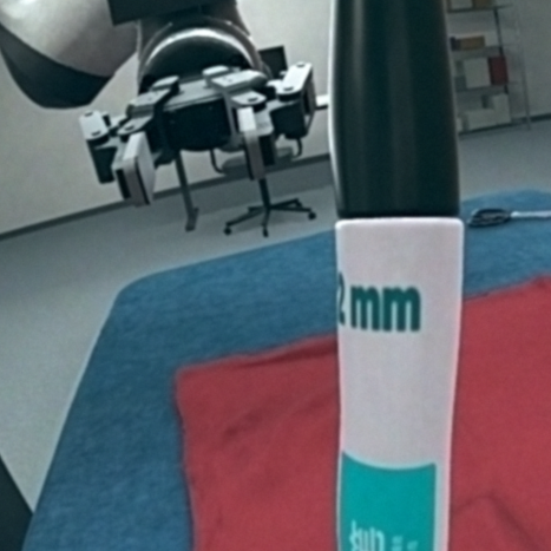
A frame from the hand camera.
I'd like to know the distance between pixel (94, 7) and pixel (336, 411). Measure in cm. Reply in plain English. Pixel (336, 411) lies at a distance from pixel (94, 7) of about 35.5 centimetres.
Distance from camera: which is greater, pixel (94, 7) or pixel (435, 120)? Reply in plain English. Given pixel (94, 7) and pixel (435, 120), the farther one from the lens is pixel (94, 7).
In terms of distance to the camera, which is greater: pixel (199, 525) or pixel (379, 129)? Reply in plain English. Comparing pixel (379, 129) and pixel (199, 525), the more distant object is pixel (199, 525).
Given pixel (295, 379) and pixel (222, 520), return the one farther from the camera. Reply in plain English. Comparing pixel (295, 379) with pixel (222, 520), the object at greater depth is pixel (295, 379).
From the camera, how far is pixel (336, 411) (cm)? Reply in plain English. Seen from the camera, pixel (336, 411) lies at a depth of 42.2 centimetres.
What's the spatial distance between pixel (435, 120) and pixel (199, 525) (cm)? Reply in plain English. The direct distance between pixel (435, 120) and pixel (199, 525) works out to 33.5 centimetres.
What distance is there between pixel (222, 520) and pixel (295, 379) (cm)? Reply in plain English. Pixel (222, 520) and pixel (295, 379) sit about 17.3 centimetres from each other.
